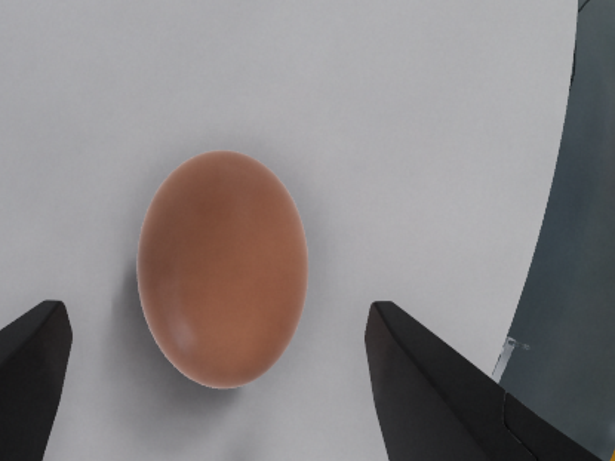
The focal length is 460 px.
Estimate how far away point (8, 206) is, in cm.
12.6
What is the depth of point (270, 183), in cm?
10.0
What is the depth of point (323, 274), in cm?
13.5
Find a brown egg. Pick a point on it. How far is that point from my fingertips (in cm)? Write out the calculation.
Where the fingertips would meet: at (215, 323), depth ≈ 9.1 cm
Brown egg: at (239, 214), depth ≈ 9.2 cm
Forward = object depth − fingertip depth = 9.2 − 9.1 = 0.1 cm
Right of the fingertips ≈ 0.5 cm
Down from the fingertips ≈ -2.2 cm
Total distance = √(forward² + right² + down²) = √(0.1² + 0.5² + (-2.2)²) = 2.3 cm
